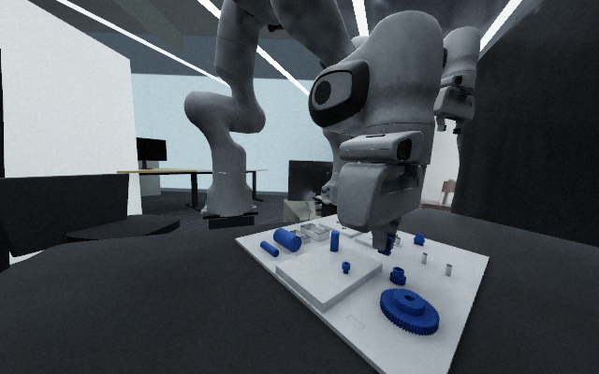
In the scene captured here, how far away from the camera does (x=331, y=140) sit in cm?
78.4

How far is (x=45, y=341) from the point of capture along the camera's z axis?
18.5cm

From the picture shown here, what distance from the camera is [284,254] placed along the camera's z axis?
1.186ft

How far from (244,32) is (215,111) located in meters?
0.220

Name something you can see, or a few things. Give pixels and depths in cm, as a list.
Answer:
- large blue gear (398, 305): 22.3 cm
- large blue cylinder (285, 237): 37.6 cm

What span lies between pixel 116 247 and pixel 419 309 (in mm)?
539

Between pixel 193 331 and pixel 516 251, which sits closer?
pixel 193 331

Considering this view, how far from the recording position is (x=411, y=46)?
0.202m

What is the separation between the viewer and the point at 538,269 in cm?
35.2

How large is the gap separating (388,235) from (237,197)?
0.481 m

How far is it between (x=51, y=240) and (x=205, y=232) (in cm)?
126.0

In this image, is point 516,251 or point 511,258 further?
point 516,251

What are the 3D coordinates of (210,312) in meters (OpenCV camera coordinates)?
(-0.109, 0.154, 0.227)

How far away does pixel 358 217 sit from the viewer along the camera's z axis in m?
0.192

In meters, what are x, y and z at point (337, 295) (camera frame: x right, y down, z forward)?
(0.049, 0.140, 0.238)

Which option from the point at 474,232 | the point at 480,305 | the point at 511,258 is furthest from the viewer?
the point at 474,232

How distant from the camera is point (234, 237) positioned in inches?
17.73

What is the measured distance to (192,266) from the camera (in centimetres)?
32.1
